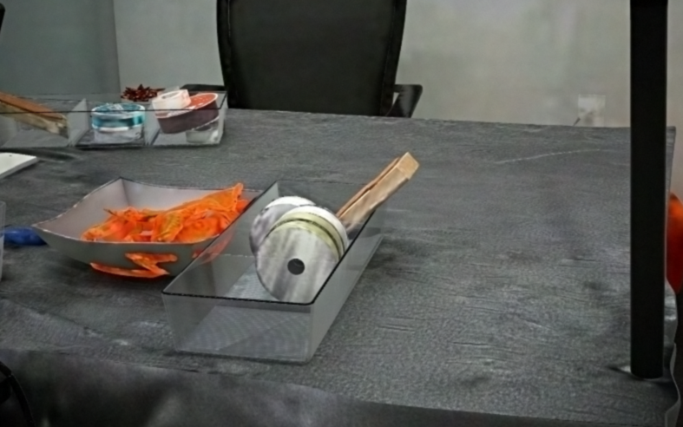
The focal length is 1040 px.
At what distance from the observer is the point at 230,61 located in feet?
7.970

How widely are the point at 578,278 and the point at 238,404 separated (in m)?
0.377

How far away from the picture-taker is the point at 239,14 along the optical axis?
2429mm

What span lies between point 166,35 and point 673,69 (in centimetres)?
144.2

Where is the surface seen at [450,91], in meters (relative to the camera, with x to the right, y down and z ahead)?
(0.304, -0.339, 2.884)

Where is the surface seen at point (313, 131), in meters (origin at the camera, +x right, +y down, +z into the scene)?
(-0.043, -0.127, 1.611)

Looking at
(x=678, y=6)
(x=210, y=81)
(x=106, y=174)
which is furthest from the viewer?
(x=210, y=81)

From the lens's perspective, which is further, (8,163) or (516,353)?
(8,163)

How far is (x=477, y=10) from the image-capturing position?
2.795 m

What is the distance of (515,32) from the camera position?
2.784 metres

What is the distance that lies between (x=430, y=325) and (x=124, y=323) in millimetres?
273

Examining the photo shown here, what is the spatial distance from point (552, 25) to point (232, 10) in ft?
2.876

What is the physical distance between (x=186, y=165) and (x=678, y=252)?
4.605ft

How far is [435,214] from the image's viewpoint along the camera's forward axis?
1216 millimetres

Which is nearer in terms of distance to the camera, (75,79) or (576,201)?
(576,201)

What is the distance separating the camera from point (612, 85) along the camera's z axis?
275.4cm

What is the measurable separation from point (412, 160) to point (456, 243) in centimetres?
12.8

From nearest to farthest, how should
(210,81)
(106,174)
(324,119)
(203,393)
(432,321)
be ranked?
(203,393)
(432,321)
(106,174)
(324,119)
(210,81)

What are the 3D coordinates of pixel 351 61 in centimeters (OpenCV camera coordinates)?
(2.2, -35.2, 240.5)

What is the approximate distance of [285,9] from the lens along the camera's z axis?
242.6 cm

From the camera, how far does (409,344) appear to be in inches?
34.88

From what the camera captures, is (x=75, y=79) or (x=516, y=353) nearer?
(x=516, y=353)

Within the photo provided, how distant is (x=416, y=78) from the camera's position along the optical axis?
2901 mm
